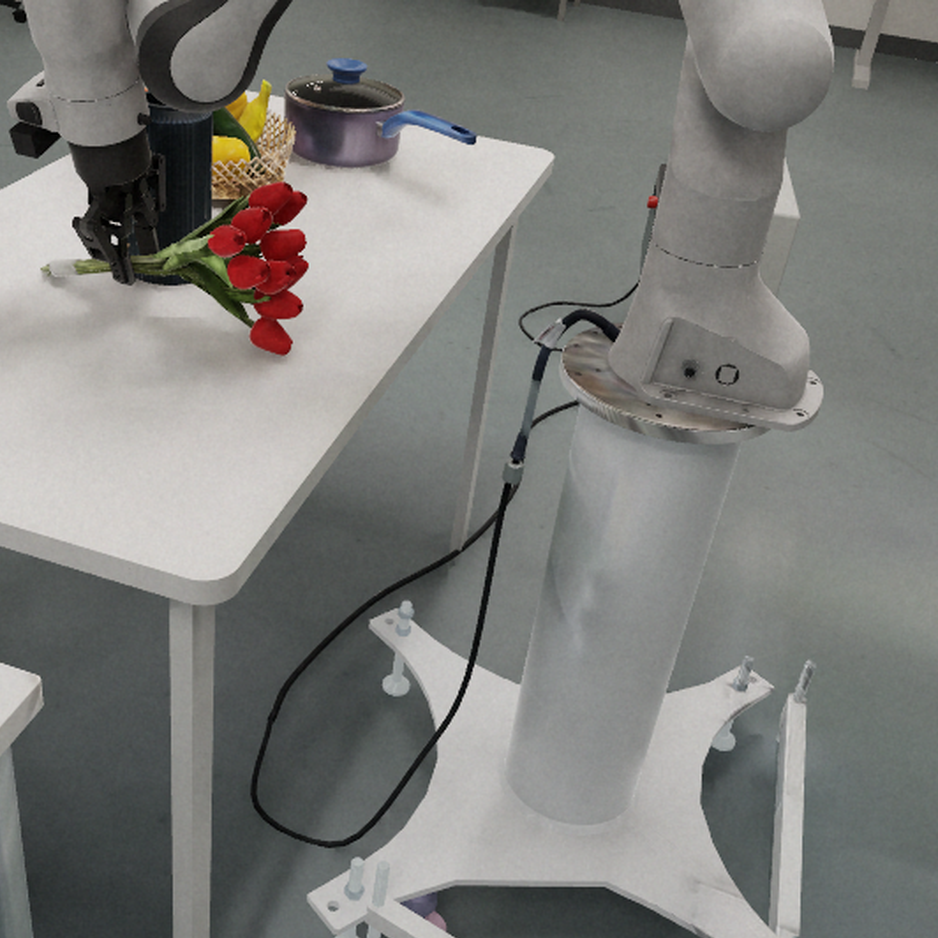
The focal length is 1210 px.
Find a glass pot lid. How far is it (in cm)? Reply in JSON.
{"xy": [348, 97], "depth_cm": 167.9}
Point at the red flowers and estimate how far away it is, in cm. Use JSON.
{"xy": [215, 258], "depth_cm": 118.4}
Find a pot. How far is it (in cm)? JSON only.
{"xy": [378, 145], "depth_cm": 170.8}
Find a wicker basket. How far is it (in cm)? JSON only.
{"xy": [245, 189], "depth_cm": 155.3}
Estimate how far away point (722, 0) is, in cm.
101.6
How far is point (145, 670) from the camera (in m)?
1.920
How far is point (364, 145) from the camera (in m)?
1.696
